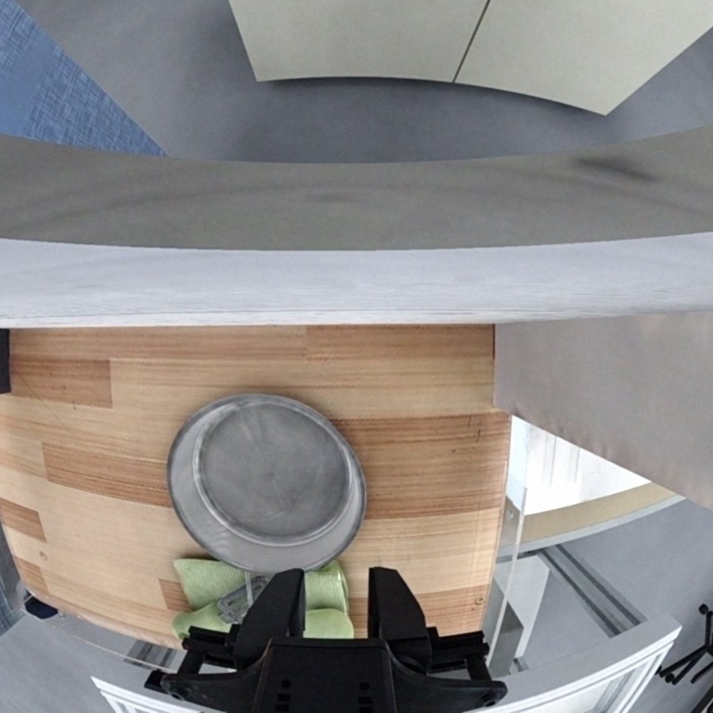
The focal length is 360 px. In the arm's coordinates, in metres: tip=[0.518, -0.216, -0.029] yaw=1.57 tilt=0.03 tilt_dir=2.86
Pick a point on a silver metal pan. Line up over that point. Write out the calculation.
Silver metal pan: at (290, 482)
Spot straight below the gripper: (337, 543)
Gap right in the image ≈ -0.026 m
Gap up in the image ≈ 0.024 m
Image right, in the arm's axes = (cos(yaw), sin(yaw)) = (cos(1.57), sin(1.57)) = (0.001, 1.000)
Image up, in the arm's axes = (-sin(yaw), cos(yaw)) = (-1.000, 0.001)
Move = gap right × image right + gap up × image up = -0.026 × (0.001, 1.000) + 0.024 × (-1.000, 0.001) = (-0.024, -0.026) m
Target = tip + move = (0.518, -0.216) + (-0.024, -0.026) = (0.494, -0.242) m
Length of the move = √((-0.024)² + (-0.026)²) = 0.035 m
Lined up already (within 0.02 m)? 0.035 ≥ 0.02, so no
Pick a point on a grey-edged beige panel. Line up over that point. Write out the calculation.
Grey-edged beige panel: at (591, 528)
Spot straight below the gripper: (337, 543)
Gap right in the image ≈ 0.247 m
Gap up in the image ≈ -0.090 m (as if seen from straight overhead; perspective puts the point's pixel above the landing spot)
Image right, in the arm's axes = (cos(yaw), sin(yaw)) = (cos(1.57), sin(1.57)) = (0.001, 1.000)
Image up, in the arm's axes = (-sin(yaw), cos(yaw)) = (-1.000, 0.001)
Move = gap right × image right + gap up × image up = 0.247 × (0.001, 1.000) + (-0.090) × (-1.000, 0.001) = (0.090, 0.247) m
Target = tip + move = (0.518, -0.216) + (0.090, 0.247) = (0.608, 0.031) m
Length of the move = √(0.090² + 0.247²) = 0.263 m
Lined up already (within 0.02 m)? 0.263 ≥ 0.02, so no
